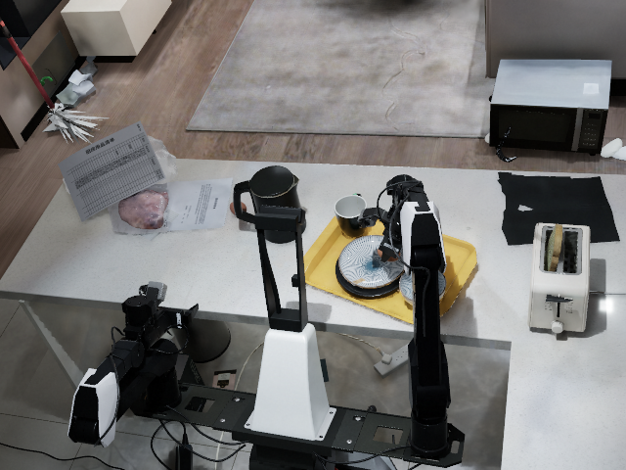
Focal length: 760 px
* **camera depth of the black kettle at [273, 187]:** 2.04 m
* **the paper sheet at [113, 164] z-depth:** 2.37 m
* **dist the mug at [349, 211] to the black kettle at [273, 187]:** 0.24 m
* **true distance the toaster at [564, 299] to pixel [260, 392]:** 0.72 m
